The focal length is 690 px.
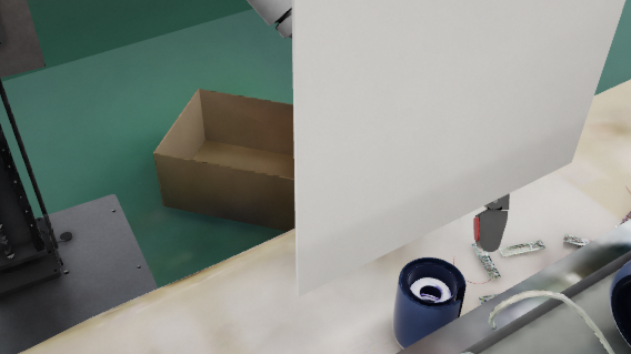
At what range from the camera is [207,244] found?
6.893 ft

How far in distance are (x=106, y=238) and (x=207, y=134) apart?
3.090 feet

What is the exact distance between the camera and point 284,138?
7.781ft

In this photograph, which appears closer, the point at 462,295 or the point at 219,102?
the point at 462,295

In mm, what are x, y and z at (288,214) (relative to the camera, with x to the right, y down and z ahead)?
(-83, 114, 2094)

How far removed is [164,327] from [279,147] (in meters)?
1.45

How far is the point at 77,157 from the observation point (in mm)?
2406

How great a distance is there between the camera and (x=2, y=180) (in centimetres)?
135.6

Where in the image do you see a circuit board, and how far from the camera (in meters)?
(520, 246), 1.106 meters

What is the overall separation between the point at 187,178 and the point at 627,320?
68.02 inches

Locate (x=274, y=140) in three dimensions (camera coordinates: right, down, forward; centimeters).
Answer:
(-14.1, -12.7, 239.0)

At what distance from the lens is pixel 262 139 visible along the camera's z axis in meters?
2.40

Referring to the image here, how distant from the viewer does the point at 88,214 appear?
1.62 m

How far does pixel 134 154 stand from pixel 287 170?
54.4 cm

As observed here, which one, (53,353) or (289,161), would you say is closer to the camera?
(53,353)

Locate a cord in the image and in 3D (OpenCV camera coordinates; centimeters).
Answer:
(521, 296), at (13.1, 7.7, 44.4)

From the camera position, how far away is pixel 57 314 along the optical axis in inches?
55.32

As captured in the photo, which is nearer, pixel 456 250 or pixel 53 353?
pixel 53 353

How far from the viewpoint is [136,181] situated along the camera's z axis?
7.589ft
